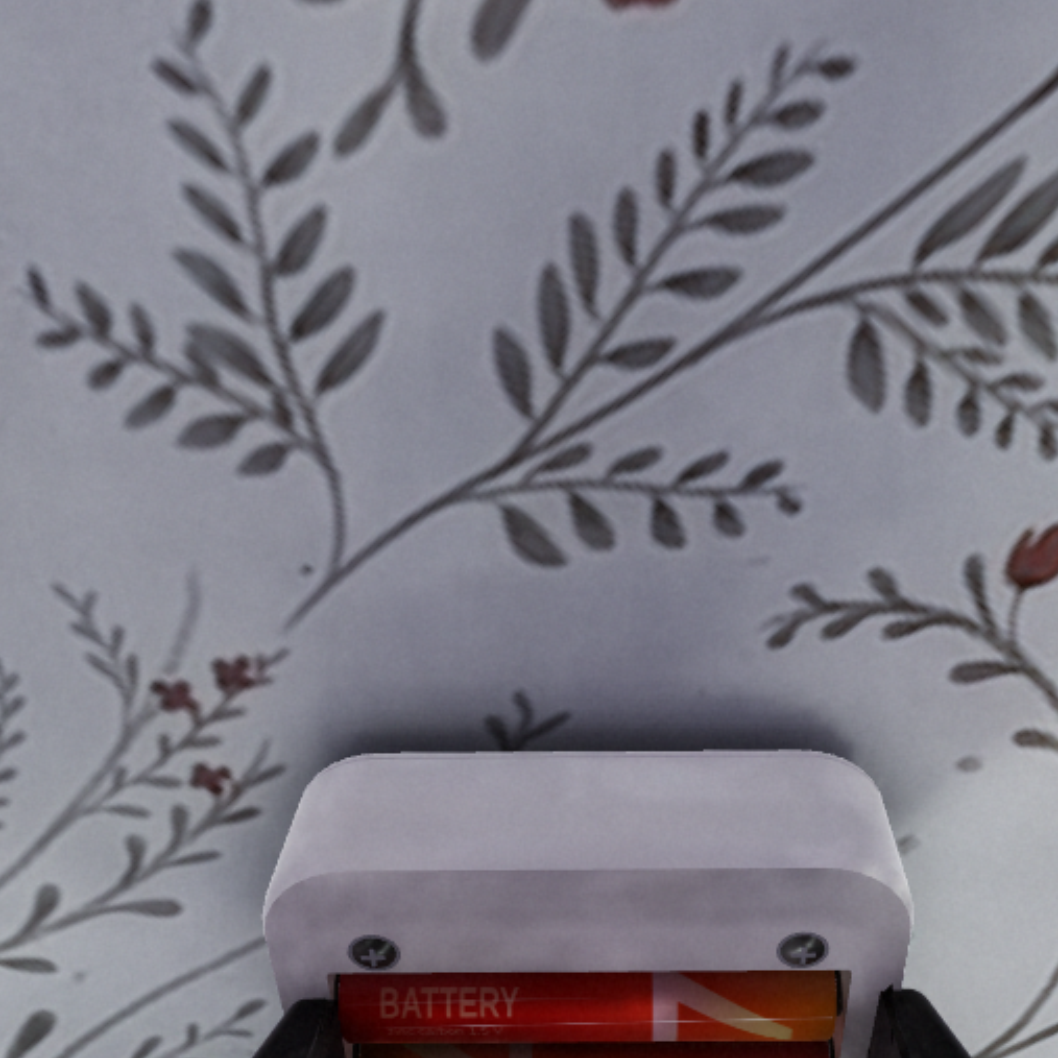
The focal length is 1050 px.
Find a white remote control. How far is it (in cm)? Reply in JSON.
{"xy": [768, 867], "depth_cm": 8.4}
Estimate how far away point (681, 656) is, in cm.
9.7
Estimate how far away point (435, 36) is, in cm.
7.4
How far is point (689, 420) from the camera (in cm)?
8.7
